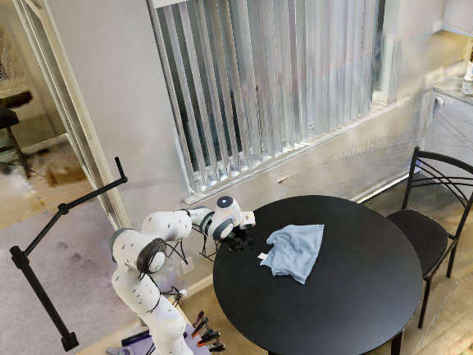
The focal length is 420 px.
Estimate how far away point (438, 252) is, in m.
2.582
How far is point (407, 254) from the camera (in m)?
2.230
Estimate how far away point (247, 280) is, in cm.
217.8
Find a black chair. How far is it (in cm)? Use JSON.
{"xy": [429, 242], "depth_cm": 264.2}
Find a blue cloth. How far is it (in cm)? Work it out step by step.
Pixel: (300, 244)
Edge pixels: (266, 240), (317, 255)
Apparent span = sqrt((317 - 266)**2 + (255 - 240)**2) = 53 px
Physical span ~ 30.1 cm
Depth = focal length * physical span / apparent span = 420 * 30.1 / 53 = 238.5 cm
